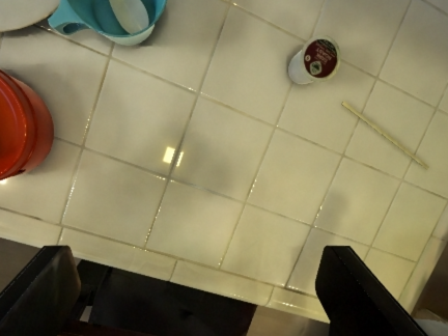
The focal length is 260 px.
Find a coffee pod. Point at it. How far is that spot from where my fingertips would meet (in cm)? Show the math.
Where the fingertips would meet: pixel (199, 245), depth ≈ 10.1 cm
Coffee pod: pixel (308, 61), depth ≈ 29.0 cm
Ahead = object depth - fingertip depth = 29.0 - 10.1 = 18.9 cm
Right of the fingertips ≈ 12.1 cm
Down from the fingertips ≈ -16.9 cm
Total distance = sqrt(ahead^2 + right^2 + down^2) = sqrt(18.9^2 + 12.1^2 + (-16.9)^2) = 28.1 cm
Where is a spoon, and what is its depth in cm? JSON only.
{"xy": [136, 22], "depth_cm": 28.9}
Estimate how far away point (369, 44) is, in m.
0.34
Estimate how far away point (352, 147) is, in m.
0.37
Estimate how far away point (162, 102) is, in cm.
31.9
